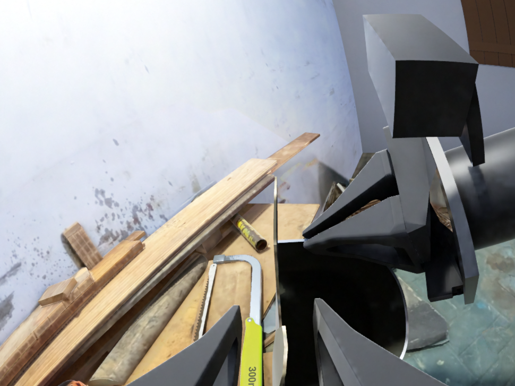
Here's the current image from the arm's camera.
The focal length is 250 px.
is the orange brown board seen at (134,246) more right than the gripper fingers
no

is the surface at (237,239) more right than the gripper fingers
no

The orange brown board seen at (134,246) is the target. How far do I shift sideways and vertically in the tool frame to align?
26.9 cm left, 13.5 cm down

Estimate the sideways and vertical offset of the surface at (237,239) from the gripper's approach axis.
8.5 cm left, 17.4 cm down

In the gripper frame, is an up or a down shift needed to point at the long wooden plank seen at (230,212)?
down

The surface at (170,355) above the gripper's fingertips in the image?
no

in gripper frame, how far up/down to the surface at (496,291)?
12.3 cm down

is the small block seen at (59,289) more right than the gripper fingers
no

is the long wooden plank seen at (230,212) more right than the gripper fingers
no

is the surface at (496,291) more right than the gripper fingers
yes

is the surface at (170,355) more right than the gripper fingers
no

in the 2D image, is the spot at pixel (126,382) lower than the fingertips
yes

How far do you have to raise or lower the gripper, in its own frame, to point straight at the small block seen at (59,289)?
15.3 cm down

